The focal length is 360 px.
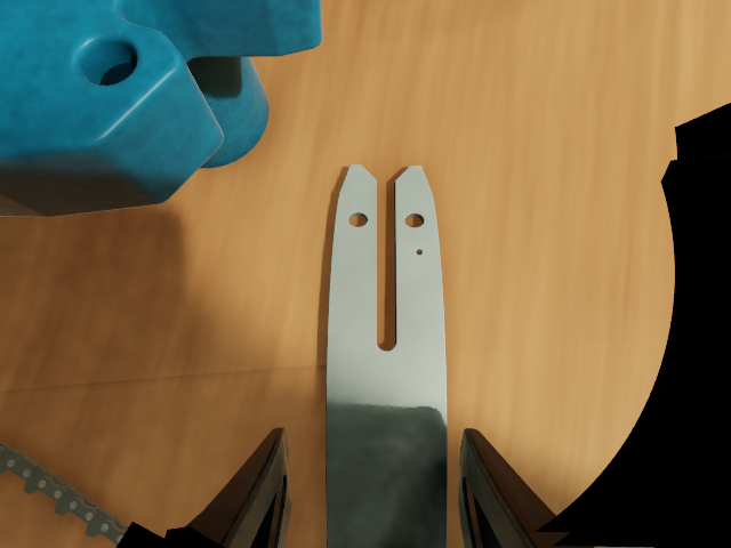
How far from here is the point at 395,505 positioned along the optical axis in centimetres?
11.2

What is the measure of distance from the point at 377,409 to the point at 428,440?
0.74 inches

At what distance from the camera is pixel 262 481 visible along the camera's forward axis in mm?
81

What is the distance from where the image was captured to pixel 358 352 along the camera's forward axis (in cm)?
12.0

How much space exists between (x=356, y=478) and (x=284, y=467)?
0.088 feet

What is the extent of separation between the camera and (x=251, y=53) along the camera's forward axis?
75 millimetres

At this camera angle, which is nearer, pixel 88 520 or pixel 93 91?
pixel 93 91

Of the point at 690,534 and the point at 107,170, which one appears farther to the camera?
the point at 107,170

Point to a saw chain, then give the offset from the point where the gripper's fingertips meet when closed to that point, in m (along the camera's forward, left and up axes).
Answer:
(50, 481), offset (0.010, 0.102, -0.016)

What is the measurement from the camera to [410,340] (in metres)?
0.12

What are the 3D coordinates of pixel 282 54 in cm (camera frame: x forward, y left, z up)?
(7.6, 1.7, 4.6)

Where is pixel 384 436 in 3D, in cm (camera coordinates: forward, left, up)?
(11.6, -0.6, -5.2)

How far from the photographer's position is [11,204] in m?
0.06

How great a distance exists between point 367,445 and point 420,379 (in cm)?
2.7

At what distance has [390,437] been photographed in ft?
0.38

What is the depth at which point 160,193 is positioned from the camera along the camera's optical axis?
0.07 m

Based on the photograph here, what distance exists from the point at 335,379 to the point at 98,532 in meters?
0.09

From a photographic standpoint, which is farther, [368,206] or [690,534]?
[368,206]

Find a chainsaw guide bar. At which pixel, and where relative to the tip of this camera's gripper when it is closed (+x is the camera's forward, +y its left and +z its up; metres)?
(371, 394), offset (0.012, 0.000, 0.011)
